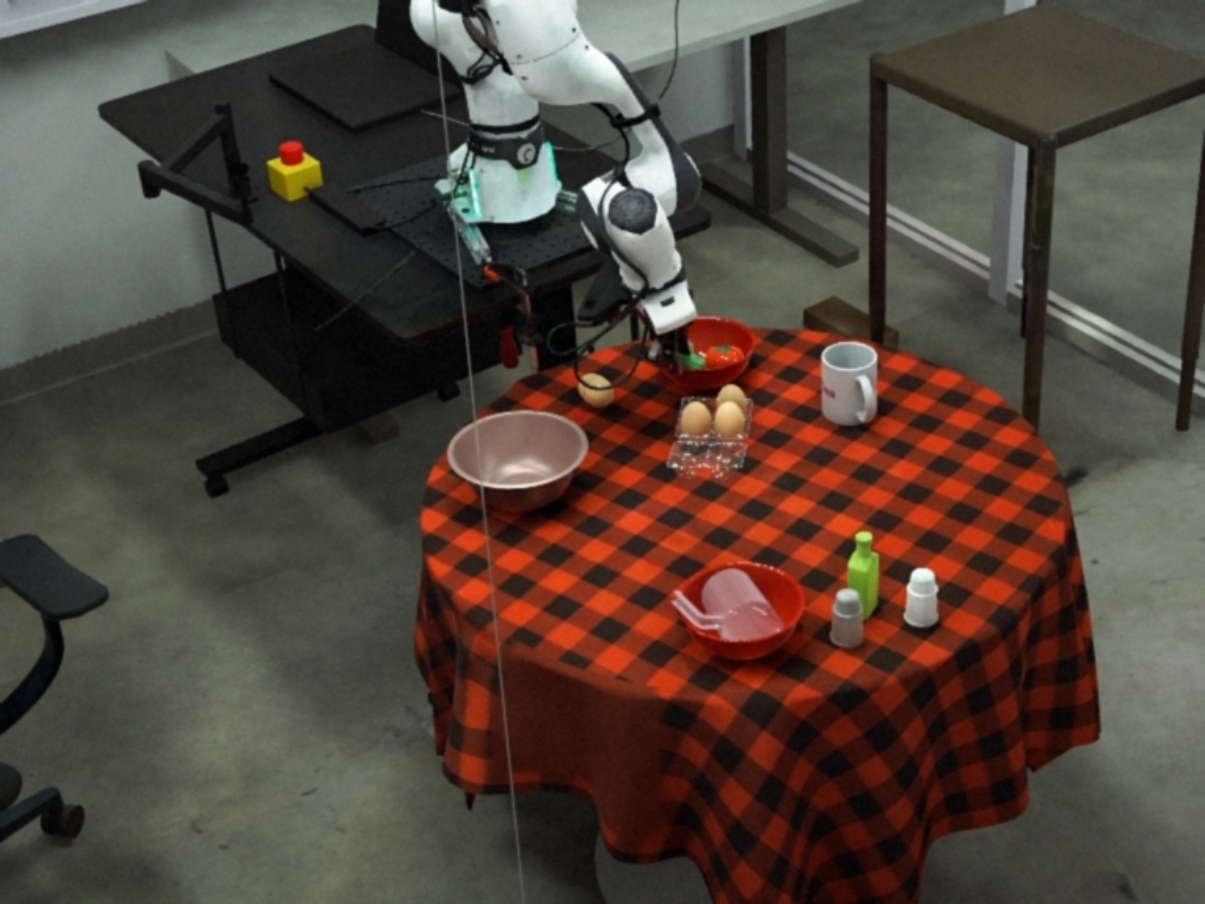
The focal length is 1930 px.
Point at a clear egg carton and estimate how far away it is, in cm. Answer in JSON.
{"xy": [695, 455], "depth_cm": 276.0}
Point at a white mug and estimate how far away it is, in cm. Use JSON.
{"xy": [854, 400], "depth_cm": 284.7}
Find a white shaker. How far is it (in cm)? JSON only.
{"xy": [917, 586], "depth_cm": 244.5}
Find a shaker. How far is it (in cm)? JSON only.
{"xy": [843, 630], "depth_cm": 243.4}
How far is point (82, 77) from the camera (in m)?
4.251
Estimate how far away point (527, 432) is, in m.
2.823
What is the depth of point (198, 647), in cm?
370.2
